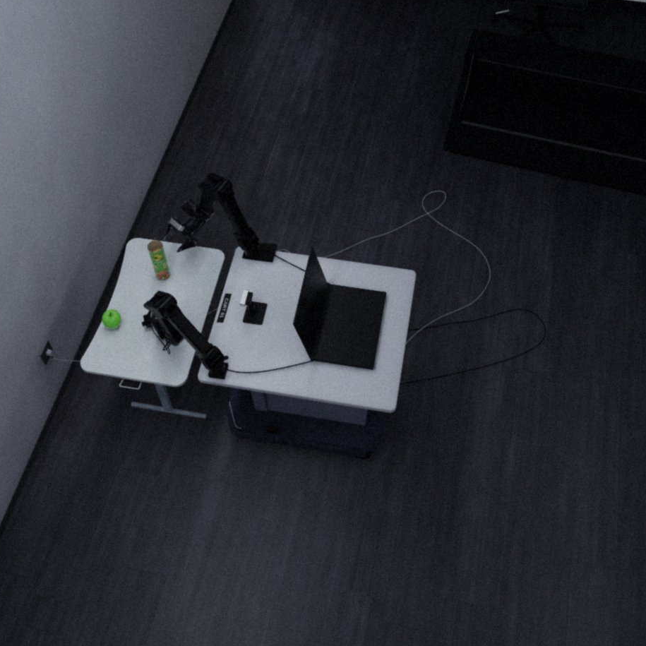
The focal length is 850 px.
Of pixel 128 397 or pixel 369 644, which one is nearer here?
pixel 369 644

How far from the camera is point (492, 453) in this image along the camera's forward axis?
4.025 metres

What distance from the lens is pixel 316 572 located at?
372.5 centimetres

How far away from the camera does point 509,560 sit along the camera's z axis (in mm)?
3748

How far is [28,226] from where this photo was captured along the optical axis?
140.36 inches

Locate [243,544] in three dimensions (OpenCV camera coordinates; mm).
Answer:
(-354, 993, 3796)

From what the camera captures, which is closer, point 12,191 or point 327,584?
point 12,191

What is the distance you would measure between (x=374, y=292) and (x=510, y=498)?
3.864 ft

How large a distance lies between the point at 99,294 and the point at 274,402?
1.208 metres

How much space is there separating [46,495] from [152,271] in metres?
1.164

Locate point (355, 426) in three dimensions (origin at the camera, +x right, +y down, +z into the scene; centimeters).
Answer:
(15.1, 48.4, 395.3)

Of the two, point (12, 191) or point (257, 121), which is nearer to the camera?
point (12, 191)

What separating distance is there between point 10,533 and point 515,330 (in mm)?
2642

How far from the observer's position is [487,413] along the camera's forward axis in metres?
4.140

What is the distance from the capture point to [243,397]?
4.043 meters

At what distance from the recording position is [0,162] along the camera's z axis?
3.257 m

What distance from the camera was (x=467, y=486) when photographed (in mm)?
3936
